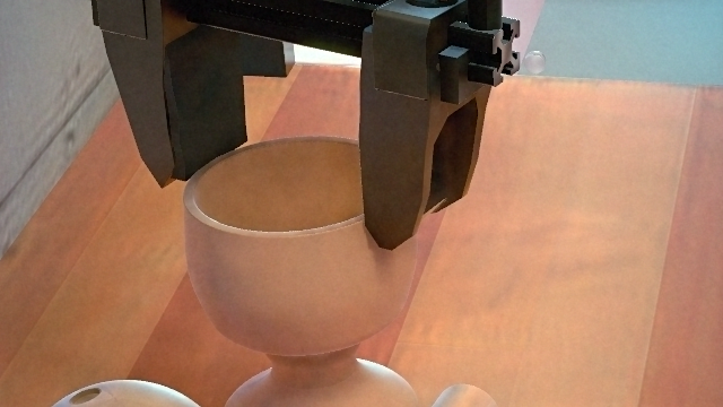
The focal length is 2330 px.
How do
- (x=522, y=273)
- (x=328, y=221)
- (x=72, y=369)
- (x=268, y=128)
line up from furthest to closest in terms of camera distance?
(x=268, y=128)
(x=522, y=273)
(x=72, y=369)
(x=328, y=221)

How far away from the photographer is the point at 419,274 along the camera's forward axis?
588mm

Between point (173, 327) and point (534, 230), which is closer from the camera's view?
point (173, 327)

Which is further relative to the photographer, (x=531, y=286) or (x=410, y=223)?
(x=531, y=286)

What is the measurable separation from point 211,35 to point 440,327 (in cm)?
11.6

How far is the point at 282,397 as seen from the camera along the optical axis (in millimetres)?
493

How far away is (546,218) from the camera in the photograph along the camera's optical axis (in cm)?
61.3

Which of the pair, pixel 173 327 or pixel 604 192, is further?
pixel 604 192

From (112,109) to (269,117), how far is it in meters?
0.048

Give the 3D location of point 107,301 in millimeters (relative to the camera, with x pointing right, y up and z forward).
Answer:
(-63, -24, 581)

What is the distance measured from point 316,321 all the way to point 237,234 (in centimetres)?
2.4

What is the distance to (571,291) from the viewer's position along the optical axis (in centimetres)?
57.7

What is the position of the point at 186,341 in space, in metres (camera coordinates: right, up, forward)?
(-0.042, -0.033, 0.561)

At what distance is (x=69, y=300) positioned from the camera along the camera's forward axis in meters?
0.582

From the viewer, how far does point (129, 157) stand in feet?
2.151

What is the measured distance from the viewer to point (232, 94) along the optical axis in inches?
19.38

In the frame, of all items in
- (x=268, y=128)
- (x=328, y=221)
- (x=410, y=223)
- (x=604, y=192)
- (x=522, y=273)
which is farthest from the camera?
(x=268, y=128)

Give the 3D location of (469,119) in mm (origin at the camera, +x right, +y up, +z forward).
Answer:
(21, 17, 462)

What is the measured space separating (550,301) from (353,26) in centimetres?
14.1

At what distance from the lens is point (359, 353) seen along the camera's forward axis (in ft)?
1.817

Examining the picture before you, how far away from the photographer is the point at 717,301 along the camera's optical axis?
570mm

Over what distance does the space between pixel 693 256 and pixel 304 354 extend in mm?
153

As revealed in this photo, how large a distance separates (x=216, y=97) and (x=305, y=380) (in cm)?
6.2
